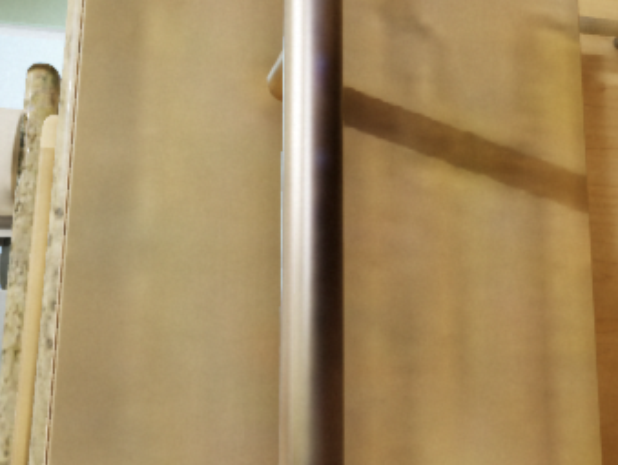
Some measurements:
How far away from the viewer does pixel (194, 137) sit, in cm? Digits only.
13.6
distance from pixel (409, 150) to pixel (137, 462), in cm? Digits only.
8.3
Depth estimate for pixel (409, 150), please. [cm] Digits only.
14.6
